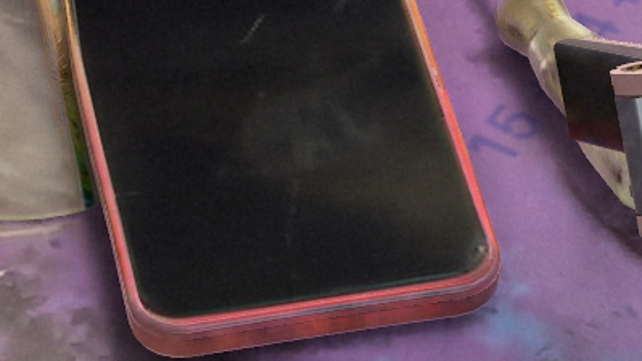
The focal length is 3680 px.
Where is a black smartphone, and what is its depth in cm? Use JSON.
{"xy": [327, 120], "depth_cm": 79.2}
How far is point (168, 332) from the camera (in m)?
0.745
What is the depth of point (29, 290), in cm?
77.1
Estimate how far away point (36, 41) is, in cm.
82.2
